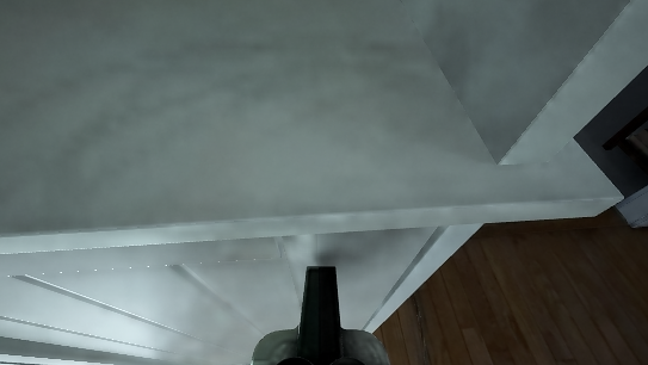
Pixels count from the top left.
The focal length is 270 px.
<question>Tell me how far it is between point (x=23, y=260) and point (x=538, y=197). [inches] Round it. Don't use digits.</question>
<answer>Six inches</answer>
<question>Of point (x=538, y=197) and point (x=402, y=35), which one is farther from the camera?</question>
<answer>Point (x=402, y=35)</answer>
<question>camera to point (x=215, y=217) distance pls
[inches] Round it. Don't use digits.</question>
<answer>Two inches</answer>
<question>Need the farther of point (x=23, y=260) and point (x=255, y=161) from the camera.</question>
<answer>Point (x=23, y=260)</answer>
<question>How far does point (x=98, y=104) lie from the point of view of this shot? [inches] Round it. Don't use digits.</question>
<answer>Three inches</answer>
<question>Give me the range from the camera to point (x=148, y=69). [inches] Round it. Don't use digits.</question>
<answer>Three inches</answer>
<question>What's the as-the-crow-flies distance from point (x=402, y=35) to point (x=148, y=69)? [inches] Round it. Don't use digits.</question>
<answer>Three inches</answer>
